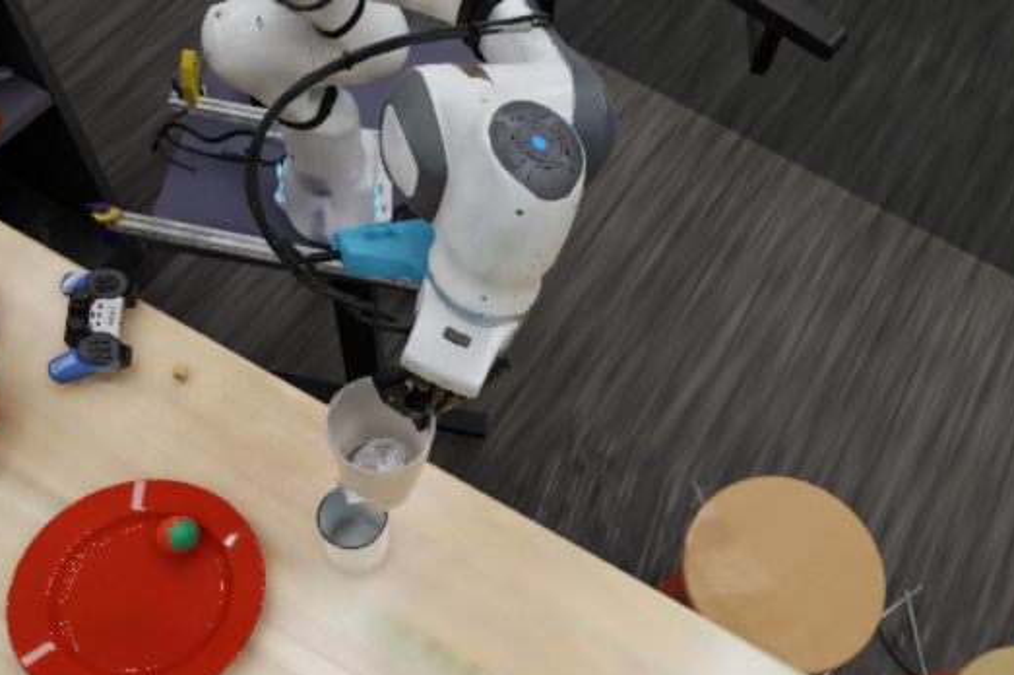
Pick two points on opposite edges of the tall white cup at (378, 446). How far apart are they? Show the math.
Physical size ≈ 9.9 cm
Opposite edges: (324, 428), (426, 462)
Size in pixels = √((426 - 324)² + (462 - 428)²) = 108 px
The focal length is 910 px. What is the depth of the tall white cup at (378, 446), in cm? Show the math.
Distance from the camera = focal length × physical size / size in pixels = 910 × 9.9 / 108 = 83.4 cm
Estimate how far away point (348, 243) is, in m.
0.716
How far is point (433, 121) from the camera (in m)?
0.622
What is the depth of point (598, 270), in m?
2.513
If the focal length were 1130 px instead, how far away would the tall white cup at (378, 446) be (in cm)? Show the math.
Distance from the camera = focal length × physical size / size in pixels = 1130 × 9.9 / 108 = 103.6 cm
